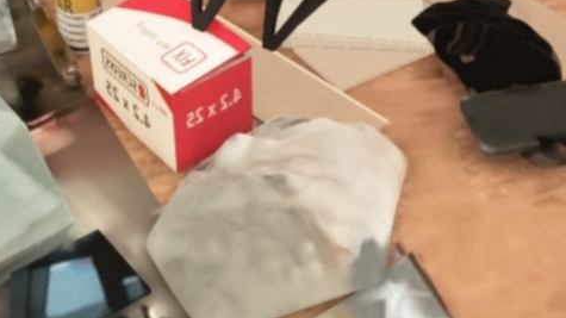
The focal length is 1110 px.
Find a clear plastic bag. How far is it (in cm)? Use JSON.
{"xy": [249, 217], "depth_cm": 86.5}
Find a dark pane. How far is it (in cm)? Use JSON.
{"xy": [62, 293], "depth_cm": 84.0}
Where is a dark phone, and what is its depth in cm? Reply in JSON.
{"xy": [541, 116], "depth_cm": 95.0}
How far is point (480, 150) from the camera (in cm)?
92.6
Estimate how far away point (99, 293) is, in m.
0.838
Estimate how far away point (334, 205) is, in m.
0.864
